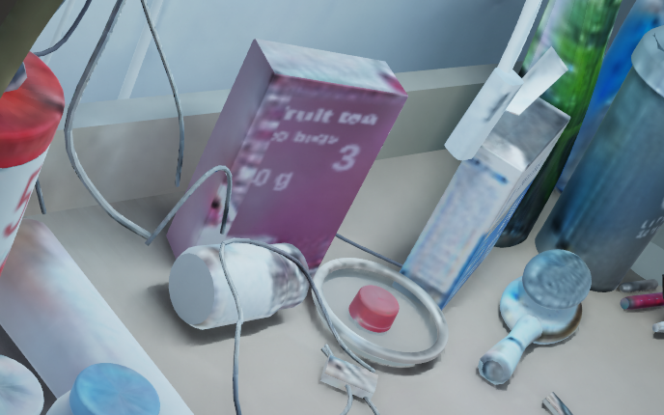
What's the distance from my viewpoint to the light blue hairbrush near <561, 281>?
40.7 inches
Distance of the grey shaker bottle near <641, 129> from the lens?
41.5 inches
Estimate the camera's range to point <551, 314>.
41.0 inches
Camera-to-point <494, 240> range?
42.5 inches
